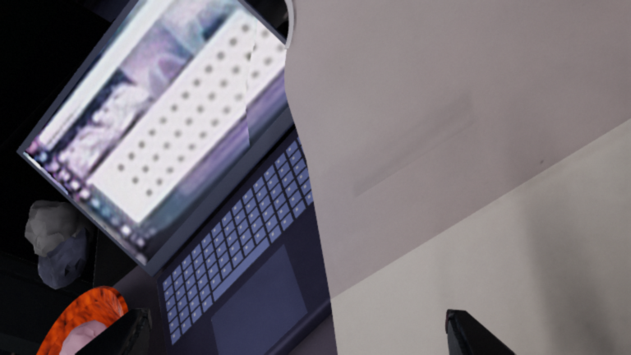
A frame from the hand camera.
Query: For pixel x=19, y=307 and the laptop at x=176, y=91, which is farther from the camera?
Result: pixel x=19, y=307
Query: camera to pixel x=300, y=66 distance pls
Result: 0.561m
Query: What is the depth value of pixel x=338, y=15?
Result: 0.551m
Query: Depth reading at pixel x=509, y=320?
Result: 0.332m
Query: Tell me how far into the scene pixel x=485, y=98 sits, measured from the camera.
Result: 0.403m
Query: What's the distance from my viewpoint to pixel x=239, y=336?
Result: 0.710m
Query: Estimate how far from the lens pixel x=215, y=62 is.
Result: 0.791m
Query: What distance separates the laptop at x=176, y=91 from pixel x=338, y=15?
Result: 0.312m
